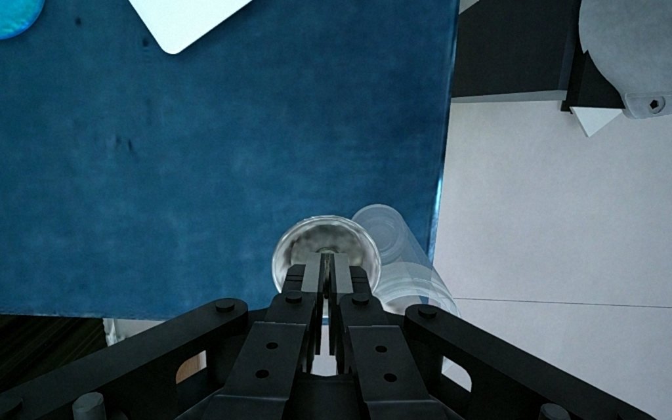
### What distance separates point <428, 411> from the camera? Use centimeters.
6.3 cm

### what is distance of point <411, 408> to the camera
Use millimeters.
63 mm

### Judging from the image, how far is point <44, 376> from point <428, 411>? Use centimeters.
7.4 cm

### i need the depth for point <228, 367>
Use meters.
0.104 m

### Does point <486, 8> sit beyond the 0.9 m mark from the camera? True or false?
false

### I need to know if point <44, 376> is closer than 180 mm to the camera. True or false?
true

